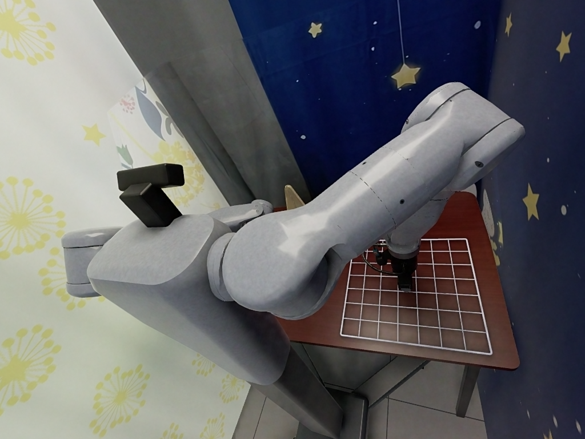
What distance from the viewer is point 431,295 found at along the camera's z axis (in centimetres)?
76.8

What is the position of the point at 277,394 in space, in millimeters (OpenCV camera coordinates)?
(-38, 443, 687)

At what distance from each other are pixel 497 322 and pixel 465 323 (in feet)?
0.228

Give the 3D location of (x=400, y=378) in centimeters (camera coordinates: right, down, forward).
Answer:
(46.5, 68.3, 116.3)

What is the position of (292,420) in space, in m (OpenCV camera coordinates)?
(-0.001, 0.968, 1.303)

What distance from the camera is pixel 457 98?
31.7 centimetres

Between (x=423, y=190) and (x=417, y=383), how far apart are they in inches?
51.14

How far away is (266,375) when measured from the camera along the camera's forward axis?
562mm

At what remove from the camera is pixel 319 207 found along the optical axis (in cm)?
31.9

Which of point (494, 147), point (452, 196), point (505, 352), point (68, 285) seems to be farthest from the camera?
point (452, 196)

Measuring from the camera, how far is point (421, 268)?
32.96 inches

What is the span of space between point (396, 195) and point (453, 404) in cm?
130.9

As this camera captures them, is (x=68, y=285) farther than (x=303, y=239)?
Yes

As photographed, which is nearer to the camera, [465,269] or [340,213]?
[340,213]

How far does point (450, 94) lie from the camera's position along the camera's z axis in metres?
0.320

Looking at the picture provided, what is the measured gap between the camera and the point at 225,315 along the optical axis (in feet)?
1.263

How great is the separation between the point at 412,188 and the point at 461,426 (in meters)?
1.304

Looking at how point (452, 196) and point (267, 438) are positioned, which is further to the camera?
point (267, 438)

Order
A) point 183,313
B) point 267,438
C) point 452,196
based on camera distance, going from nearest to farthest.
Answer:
point 183,313 → point 452,196 → point 267,438

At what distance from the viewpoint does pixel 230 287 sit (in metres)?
0.306

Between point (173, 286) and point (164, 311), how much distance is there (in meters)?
0.067

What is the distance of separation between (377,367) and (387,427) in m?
0.240

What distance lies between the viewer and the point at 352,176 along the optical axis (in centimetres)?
32.1
